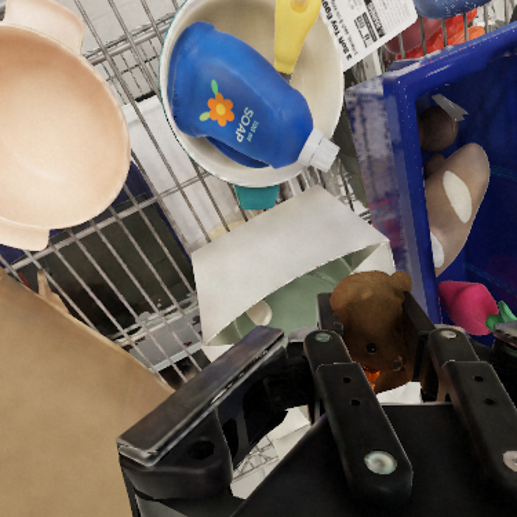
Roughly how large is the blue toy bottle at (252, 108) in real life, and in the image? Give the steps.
Real size ≈ 12.3 cm
Endpoints: (169, 62), (336, 155)
Size in pixels = √((336 - 169)² + (155 - 62)²) = 191 px
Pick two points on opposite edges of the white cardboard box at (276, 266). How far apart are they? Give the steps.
Real size ≈ 13.9 cm
Endpoints: (198, 304), (368, 222)
Size in pixels = √((368 - 198)² + (304 - 222)²) = 189 px
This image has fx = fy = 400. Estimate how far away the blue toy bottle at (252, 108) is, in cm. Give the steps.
Distance = focal length × real size / size in pixels = 400 × 12.3 / 191 = 25.8 cm
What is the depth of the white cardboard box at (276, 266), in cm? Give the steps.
Distance = focal length × real size / size in pixels = 400 × 13.9 / 189 = 29.4 cm
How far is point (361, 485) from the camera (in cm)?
7.1
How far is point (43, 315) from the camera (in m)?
0.34
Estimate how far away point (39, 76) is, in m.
0.28
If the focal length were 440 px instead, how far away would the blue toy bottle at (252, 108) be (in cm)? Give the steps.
Distance = focal length × real size / size in pixels = 440 × 12.3 / 191 = 28.3 cm
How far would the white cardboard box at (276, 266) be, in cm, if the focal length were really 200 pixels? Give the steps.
Distance = focal length × real size / size in pixels = 200 × 13.9 / 189 = 14.7 cm
